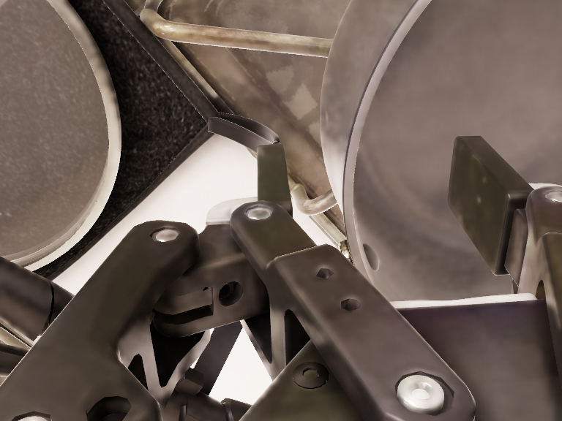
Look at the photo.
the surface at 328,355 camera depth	8.4 cm
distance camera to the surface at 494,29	23.0 cm
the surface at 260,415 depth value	7.9 cm
